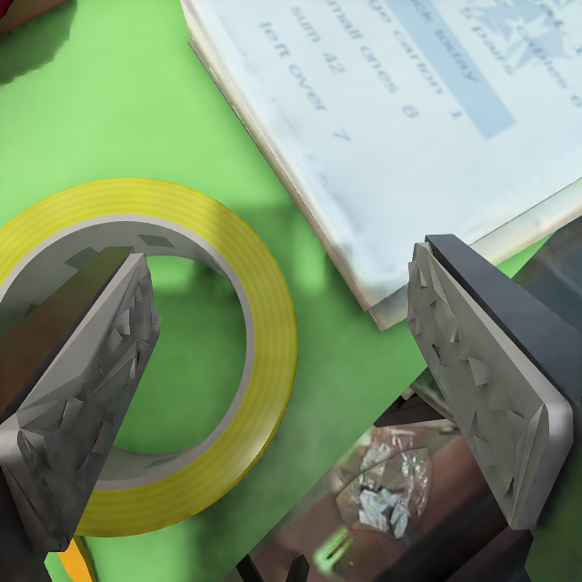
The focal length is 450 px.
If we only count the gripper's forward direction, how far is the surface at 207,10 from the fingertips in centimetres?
14.8 cm
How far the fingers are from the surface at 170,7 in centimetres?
19.4 cm
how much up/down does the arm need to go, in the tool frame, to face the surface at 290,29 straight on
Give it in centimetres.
up by 4.6 cm
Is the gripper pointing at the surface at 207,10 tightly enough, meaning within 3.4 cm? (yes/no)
no
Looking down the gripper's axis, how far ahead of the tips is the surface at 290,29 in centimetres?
14.4 cm
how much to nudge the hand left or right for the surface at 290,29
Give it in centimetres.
right by 0.6 cm
